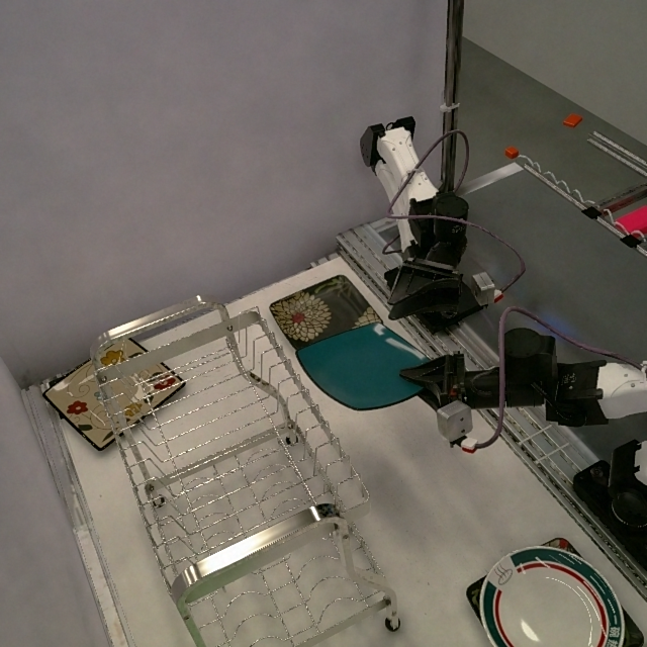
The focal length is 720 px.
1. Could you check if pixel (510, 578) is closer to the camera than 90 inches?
Yes
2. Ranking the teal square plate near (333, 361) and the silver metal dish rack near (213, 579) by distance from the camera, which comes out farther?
The teal square plate
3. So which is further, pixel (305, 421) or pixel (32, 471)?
Pixel (305, 421)
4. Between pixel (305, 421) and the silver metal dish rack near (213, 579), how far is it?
Approx. 24 inches
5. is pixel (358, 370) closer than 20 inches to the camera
No
